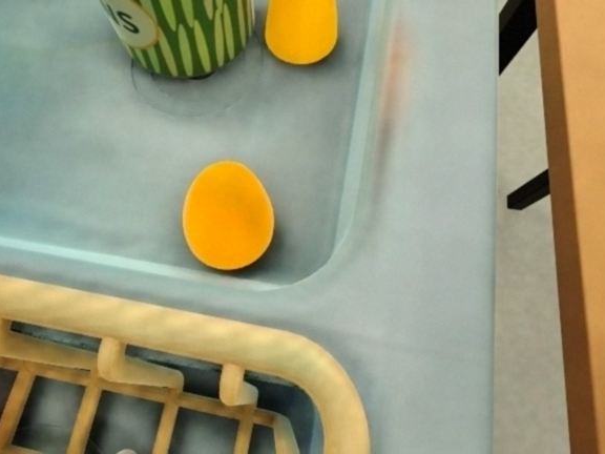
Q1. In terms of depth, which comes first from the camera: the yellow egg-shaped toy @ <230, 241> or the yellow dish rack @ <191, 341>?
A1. yellow dish rack

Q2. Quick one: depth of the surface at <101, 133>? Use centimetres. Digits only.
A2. 15.2

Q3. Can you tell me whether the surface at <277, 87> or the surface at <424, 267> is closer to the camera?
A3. surface at <424, 267>

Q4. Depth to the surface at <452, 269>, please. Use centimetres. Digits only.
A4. 8.4

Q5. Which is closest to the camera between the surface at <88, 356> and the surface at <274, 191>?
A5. surface at <88, 356>

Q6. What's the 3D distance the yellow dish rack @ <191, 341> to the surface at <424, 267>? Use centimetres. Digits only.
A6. 5.2

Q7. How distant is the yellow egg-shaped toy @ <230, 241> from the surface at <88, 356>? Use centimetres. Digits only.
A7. 5.4

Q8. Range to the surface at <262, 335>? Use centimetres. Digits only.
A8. 6.9

